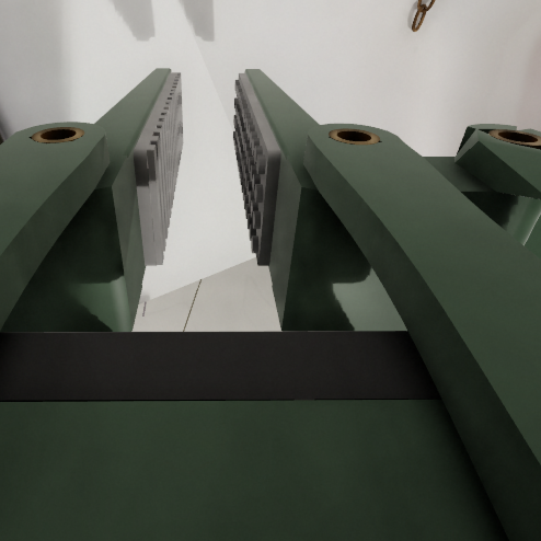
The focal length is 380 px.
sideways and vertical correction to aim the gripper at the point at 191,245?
0.010 m left, 0.081 m down.
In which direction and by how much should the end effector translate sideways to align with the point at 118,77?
0.039 m left.
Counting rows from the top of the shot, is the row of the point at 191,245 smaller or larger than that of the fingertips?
Larger.
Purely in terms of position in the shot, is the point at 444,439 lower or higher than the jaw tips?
Lower.
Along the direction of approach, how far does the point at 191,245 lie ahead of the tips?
~0.044 m.
